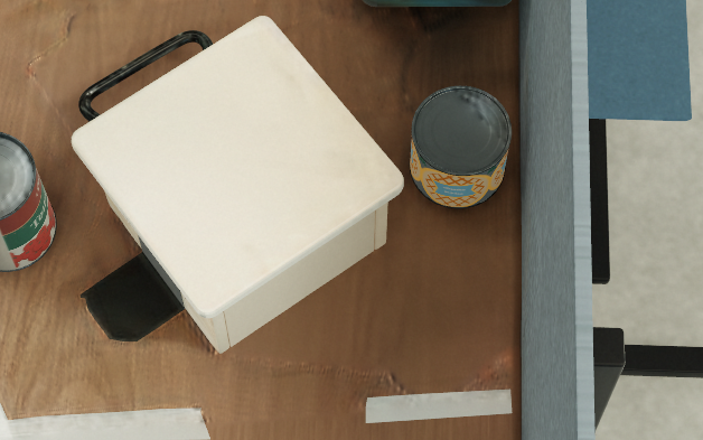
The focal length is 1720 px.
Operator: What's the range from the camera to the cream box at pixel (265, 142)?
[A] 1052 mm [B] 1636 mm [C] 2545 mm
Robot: A
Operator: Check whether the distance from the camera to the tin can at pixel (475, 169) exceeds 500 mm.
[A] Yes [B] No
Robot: A
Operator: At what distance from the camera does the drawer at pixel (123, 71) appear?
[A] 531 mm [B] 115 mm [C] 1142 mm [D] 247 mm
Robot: C
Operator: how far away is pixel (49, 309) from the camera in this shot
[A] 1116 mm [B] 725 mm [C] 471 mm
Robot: A
